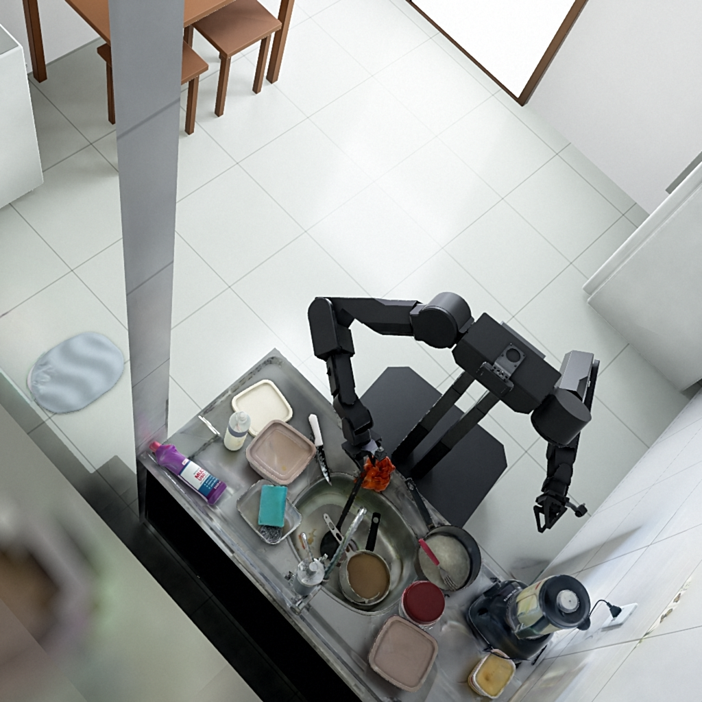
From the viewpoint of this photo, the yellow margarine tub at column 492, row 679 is 8 feet away.
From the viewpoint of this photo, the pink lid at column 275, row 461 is 8 feet away.
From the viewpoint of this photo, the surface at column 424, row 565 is 8 feet away.
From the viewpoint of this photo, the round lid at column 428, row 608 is 8 feet away.
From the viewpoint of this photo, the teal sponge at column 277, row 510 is 8 feet away.
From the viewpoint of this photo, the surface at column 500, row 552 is 11 feet away.
